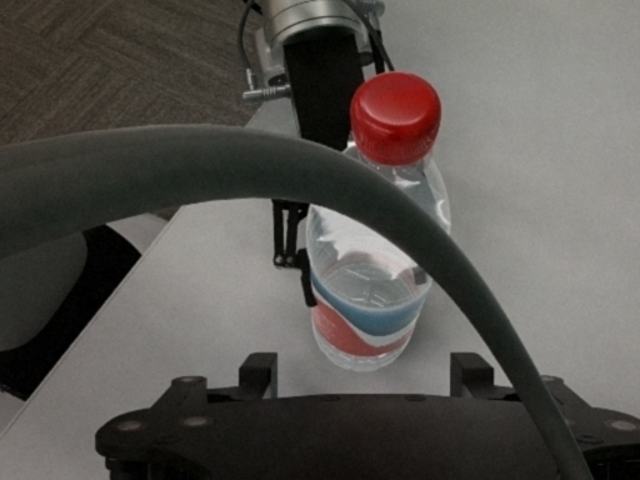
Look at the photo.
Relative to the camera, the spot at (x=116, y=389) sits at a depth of 0.404 metres.
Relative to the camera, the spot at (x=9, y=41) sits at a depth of 1.564 metres.
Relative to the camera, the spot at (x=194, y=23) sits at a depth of 1.585 metres.
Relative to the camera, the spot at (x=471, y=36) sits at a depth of 0.539 metres.
